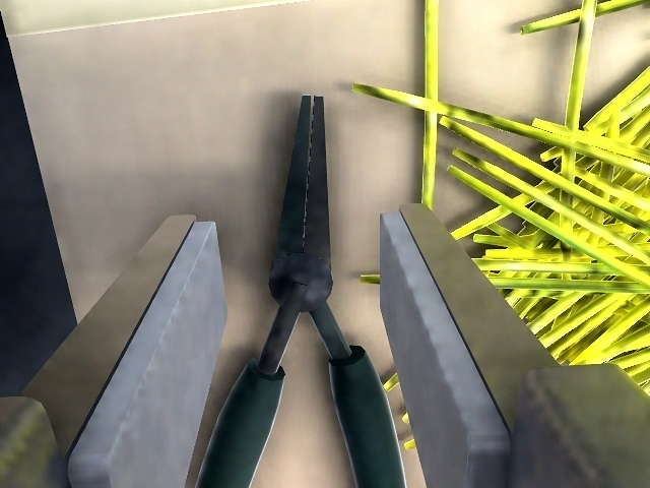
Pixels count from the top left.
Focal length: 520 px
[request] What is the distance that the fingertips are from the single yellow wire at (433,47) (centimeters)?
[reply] Approximately 4.5 cm.
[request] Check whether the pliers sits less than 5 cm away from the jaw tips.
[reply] Yes.
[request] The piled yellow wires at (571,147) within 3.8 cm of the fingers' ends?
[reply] No.
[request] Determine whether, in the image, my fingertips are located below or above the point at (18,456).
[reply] The fingertips appear above the point at (18,456) in the image.
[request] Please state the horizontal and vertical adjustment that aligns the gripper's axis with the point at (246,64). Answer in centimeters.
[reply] Aligning the claw with the point at (246,64) in the gripper's frame takes 1.0 cm left and 2.9 cm up.
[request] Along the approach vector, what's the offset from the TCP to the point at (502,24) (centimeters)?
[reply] 2.4 cm from the fingertips.
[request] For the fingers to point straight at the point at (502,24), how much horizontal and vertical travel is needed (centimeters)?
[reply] Jog 3.7 cm right and 3.6 cm up.
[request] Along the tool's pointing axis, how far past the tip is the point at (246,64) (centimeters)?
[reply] That'd be 2.4 cm.
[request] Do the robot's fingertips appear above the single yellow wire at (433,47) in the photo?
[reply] No.
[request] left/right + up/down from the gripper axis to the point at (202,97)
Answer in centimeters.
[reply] The sideways and vertical offset from the gripper's axis to the point at (202,97) is 1.8 cm left and 2.3 cm up.
